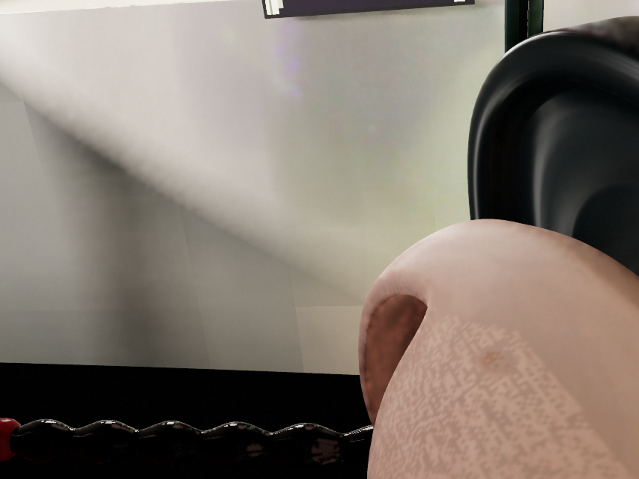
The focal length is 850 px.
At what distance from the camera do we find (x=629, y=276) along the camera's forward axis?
0.538 feet

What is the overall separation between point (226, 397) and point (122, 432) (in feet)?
4.27

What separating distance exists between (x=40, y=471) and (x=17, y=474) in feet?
0.16

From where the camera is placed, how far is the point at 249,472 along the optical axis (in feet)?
5.29

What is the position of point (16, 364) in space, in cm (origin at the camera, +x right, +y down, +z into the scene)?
(-58.7, 24.3, 165.7)

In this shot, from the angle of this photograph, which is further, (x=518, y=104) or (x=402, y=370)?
(x=518, y=104)

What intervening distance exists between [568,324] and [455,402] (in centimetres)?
2.5

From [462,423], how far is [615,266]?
0.04m

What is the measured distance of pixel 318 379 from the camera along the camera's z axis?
1.53m

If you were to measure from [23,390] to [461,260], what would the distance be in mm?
1613

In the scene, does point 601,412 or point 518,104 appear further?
point 518,104

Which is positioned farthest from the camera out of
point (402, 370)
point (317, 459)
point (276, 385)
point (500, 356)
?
point (276, 385)

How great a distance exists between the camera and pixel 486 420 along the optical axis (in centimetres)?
15.0

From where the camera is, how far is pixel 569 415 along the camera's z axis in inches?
5.52

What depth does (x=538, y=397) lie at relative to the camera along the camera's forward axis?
14.6cm

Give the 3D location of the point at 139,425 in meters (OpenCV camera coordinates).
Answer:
(-0.339, 0.351, 1.614)

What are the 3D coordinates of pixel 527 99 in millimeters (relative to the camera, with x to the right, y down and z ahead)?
(54, -37, 224)

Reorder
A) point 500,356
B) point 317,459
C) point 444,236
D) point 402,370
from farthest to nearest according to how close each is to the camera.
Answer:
point 317,459 > point 444,236 > point 402,370 > point 500,356

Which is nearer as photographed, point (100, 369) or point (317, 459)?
point (317, 459)

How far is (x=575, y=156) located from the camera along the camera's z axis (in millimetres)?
220

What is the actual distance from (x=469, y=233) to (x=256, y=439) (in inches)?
4.90

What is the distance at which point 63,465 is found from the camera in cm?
168.5

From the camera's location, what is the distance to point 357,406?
60.11 inches
